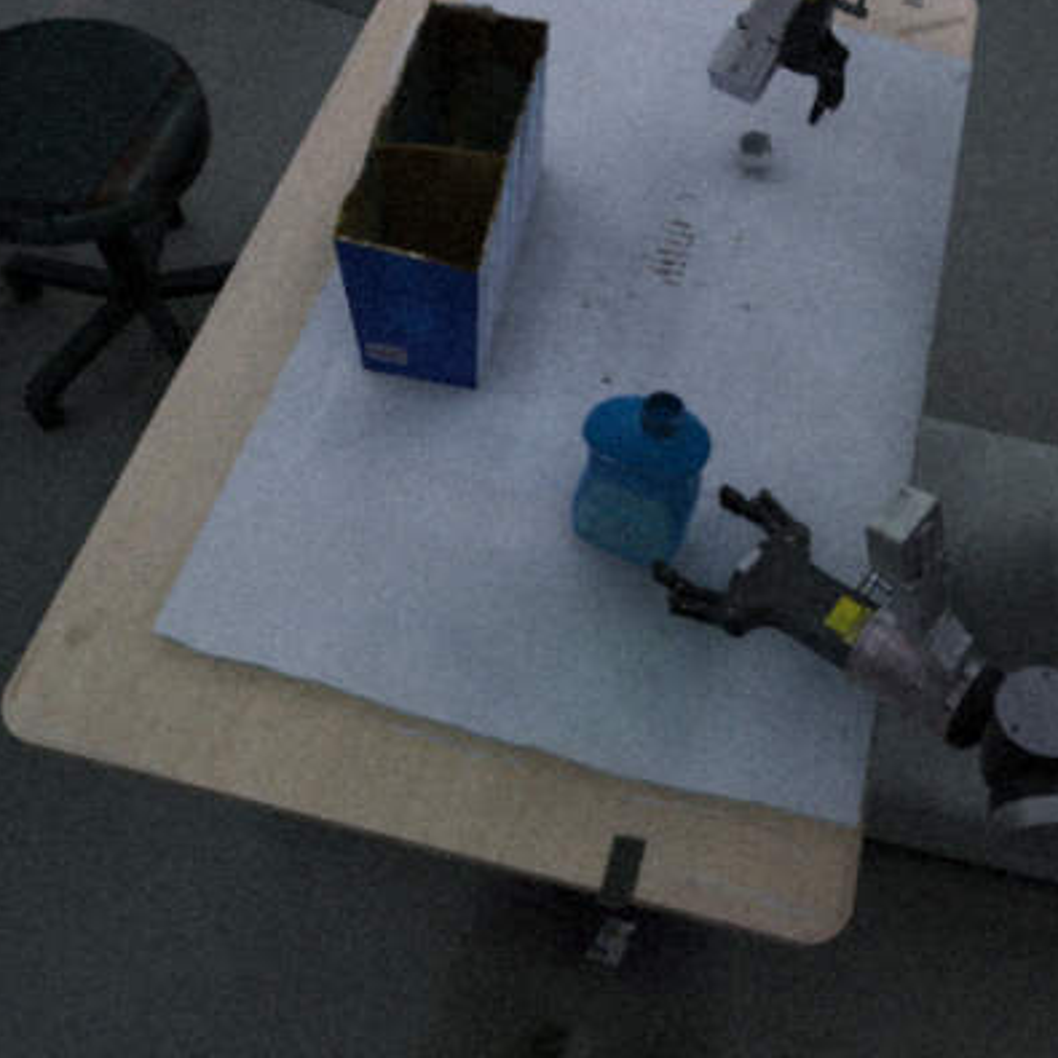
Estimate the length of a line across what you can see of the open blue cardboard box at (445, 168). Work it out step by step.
Actual size ≈ 30.2 cm
Edges: (387, 374), (492, 6)
Size in pixels = √((492 - 387)² + (374 - 6)²) = 383 px
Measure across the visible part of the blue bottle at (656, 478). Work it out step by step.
Actual size ≈ 7.9 cm
Edges: (584, 461), (698, 489)
Size in pixels = √((698 - 584)² + (489 - 461)²) = 117 px
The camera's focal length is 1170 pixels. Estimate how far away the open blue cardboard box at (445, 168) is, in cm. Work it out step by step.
Depth = focal length × actual size / size in pixels = 1170 × 30.2 / 383 = 92.3 cm
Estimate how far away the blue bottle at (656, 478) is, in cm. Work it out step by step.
Depth = focal length × actual size / size in pixels = 1170 × 7.9 / 117 = 79.0 cm
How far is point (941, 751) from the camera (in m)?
1.213
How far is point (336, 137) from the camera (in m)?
1.055
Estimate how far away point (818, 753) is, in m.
0.818
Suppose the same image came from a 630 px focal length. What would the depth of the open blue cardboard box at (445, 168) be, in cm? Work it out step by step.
Depth = focal length × actual size / size in pixels = 630 × 30.2 / 383 = 49.7 cm
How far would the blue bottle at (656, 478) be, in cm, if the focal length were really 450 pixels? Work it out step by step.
Depth = focal length × actual size / size in pixels = 450 × 7.9 / 117 = 30.4 cm
